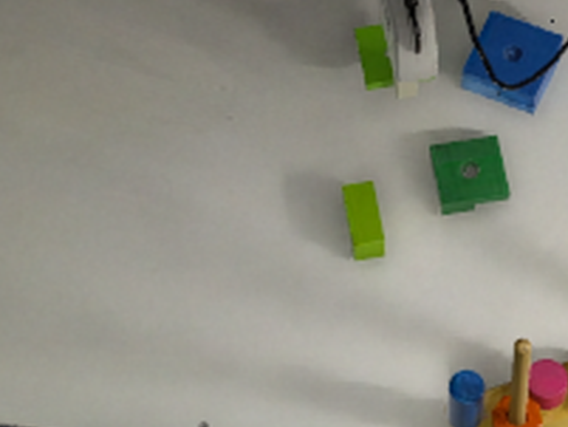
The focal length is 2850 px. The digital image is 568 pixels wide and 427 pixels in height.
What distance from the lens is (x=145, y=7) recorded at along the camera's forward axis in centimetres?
257.3

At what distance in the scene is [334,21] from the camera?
8.391ft

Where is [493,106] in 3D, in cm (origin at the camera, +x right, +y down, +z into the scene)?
(18.4, -9.5, 250.9)

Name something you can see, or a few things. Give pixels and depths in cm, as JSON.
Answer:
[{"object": "dark green square block", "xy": [445, 173], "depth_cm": 245.6}, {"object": "light green block", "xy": [360, 230], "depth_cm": 242.3}]

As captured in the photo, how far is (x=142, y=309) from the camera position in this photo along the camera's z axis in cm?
243.0

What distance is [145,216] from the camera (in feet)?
8.110

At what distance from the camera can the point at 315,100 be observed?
2520 mm

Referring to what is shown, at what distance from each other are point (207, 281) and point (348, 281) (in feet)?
0.395

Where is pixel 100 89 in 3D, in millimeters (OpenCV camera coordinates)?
(-163, -110, 2534)

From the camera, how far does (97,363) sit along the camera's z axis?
2408mm

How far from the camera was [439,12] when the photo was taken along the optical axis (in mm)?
2557

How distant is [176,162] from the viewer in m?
2.496
